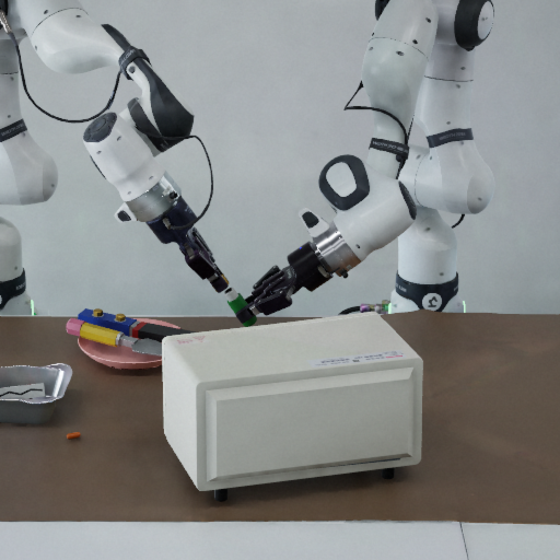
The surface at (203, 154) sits 14.7 feet from the camera.
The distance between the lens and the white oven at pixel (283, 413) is 10.6 feet.
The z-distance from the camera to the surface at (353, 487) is 10.9 feet.
